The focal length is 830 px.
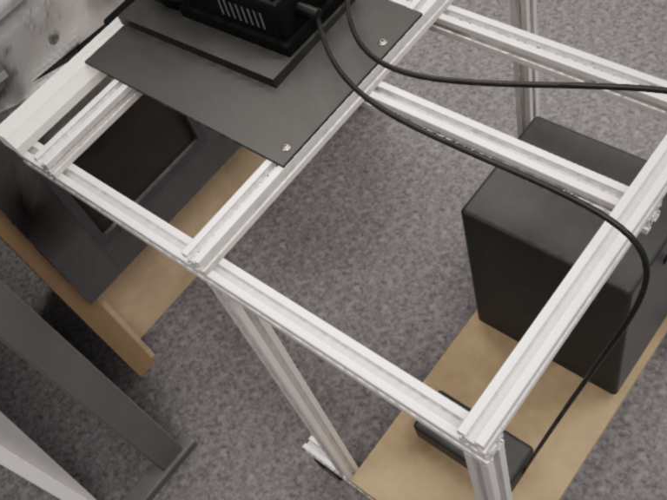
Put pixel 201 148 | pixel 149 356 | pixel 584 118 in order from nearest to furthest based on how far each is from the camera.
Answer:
1. pixel 201 148
2. pixel 149 356
3. pixel 584 118

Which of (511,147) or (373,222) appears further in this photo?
(373,222)

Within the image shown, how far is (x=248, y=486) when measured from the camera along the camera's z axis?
116.8 centimetres

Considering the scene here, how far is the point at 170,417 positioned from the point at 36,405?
233 millimetres

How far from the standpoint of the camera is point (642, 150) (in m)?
1.324

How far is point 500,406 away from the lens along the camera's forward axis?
1.697 feet

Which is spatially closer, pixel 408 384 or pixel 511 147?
pixel 408 384

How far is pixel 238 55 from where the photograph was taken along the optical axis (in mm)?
727

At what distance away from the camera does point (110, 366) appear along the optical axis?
1.328 metres

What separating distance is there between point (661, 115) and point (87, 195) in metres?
0.482

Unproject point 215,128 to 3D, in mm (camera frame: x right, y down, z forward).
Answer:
(-99, -102, 699)

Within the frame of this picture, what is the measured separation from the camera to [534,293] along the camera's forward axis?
953 millimetres

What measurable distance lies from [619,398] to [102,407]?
638 millimetres

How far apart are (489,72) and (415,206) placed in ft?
1.021

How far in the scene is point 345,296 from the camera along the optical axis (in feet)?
4.267

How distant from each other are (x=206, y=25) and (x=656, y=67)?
937mm

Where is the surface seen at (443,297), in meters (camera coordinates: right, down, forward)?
(0.167, 0.072, 1.261)

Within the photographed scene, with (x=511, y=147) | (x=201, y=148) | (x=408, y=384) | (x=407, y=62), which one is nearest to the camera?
(x=408, y=384)

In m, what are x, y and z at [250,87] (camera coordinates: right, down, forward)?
(-0.071, -0.140, 0.716)

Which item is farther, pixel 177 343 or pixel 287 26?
pixel 177 343

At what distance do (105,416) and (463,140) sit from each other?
60.6 centimetres

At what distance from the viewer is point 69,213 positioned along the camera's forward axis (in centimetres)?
103.3

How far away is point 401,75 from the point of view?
1529mm
